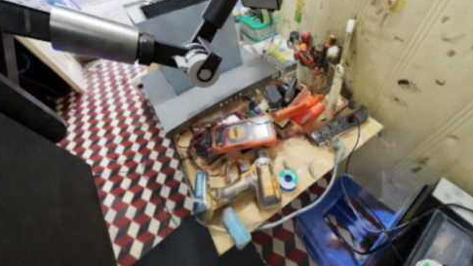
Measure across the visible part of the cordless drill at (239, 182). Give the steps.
True size ≈ 21.6 cm
Opposite edges: (194, 192), (275, 175)
Size in the image = sqrt((275 - 194)^2 + (192 - 175)^2) = 83 px
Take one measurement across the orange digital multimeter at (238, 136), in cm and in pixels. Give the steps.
True size ≈ 19.2 cm
Opposite edges: (211, 143), (274, 129)
Size in the image = sqrt((274 - 211)^2 + (143 - 129)^2) = 65 px
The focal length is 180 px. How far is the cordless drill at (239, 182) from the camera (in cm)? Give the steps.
Distance from the camera = focal length * true size / size in the image = 180 * 21.6 / 83 = 46.8 cm
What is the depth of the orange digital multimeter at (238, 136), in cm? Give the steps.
Distance from the camera = focal length * true size / size in the image = 180 * 19.2 / 65 = 53.2 cm
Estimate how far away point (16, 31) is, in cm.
30.8
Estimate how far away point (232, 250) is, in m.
0.720
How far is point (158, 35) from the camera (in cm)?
58.4
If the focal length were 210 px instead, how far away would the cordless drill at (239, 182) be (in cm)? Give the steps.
Distance from the camera = focal length * true size / size in the image = 210 * 21.6 / 83 = 54.7 cm
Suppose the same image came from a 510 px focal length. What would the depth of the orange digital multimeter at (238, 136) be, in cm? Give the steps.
Distance from the camera = focal length * true size / size in the image = 510 * 19.2 / 65 = 150.6 cm
